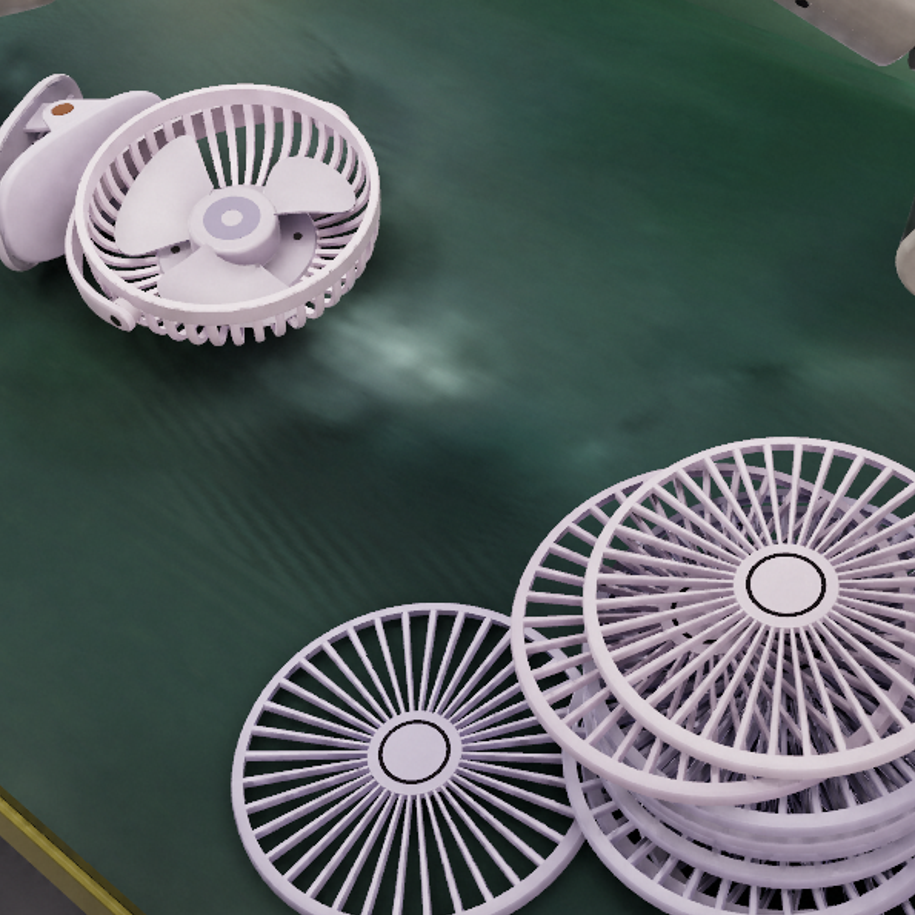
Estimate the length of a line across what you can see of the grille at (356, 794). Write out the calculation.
Real size: about 10.3 cm
Edge pixels: (240, 838), (510, 738)
Apparent size = sqrt((510 - 240)^2 + (838 - 738)^2) = 288 px
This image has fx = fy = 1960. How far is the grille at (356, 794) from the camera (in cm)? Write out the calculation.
Distance from the camera = focal length * real size / apparent size = 1960 * 10.3 / 288 = 70.1 cm
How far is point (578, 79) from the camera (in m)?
1.009
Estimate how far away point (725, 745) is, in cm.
65.3
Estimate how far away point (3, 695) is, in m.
0.778
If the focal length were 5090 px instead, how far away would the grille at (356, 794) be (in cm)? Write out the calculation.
Distance from the camera = focal length * real size / apparent size = 5090 * 10.3 / 288 = 182.0 cm
